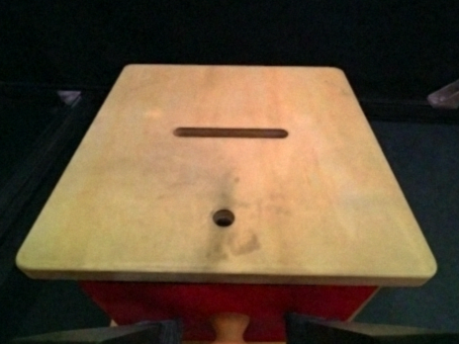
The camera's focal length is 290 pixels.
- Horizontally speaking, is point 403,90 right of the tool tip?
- yep
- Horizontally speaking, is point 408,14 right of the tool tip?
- yep
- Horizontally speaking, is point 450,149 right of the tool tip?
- yep
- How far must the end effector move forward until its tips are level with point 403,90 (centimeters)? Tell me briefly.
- Close to 20.4 centimeters.
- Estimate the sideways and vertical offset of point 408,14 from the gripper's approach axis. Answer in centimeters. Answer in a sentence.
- It's 16.7 centimeters right and 22.2 centimeters up in the gripper's frame.
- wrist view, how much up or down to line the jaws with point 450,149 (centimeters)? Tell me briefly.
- 9.5 centimeters up relative to the gripper axis.
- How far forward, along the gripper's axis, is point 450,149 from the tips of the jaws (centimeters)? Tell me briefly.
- 17.3 centimeters forward.
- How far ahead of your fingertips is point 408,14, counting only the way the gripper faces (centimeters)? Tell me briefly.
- 14.1 centimeters more.
